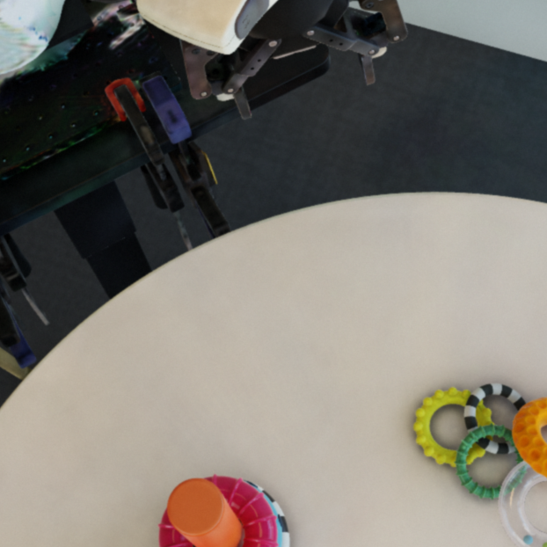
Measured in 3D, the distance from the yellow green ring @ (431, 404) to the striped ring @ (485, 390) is 4.7 centimetres.
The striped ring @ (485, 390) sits 92.5 centimetres from the camera.
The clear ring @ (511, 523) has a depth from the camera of 87.8 centimetres.
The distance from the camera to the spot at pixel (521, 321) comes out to 96.9 centimetres.
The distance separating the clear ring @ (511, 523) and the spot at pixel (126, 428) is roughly 33.7 centimetres.
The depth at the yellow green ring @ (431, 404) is 93.7 centimetres.
